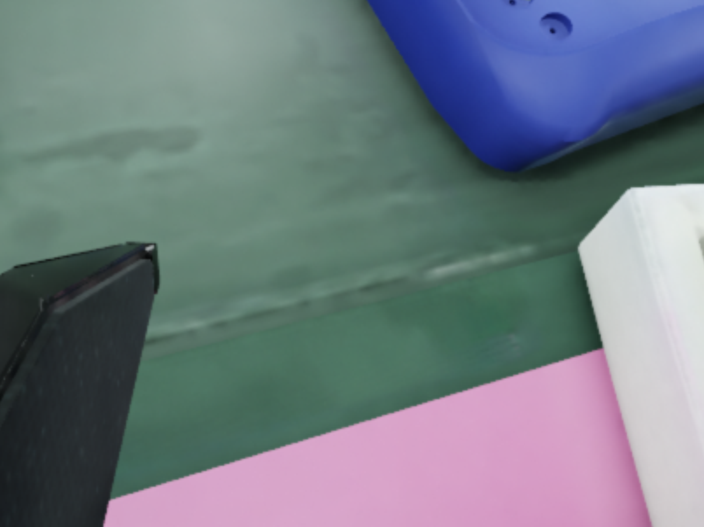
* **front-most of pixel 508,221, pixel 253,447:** Pixel 253,447.
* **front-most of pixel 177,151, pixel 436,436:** Pixel 436,436.
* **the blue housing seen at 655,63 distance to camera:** 362 mm.
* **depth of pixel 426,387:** 327 mm.
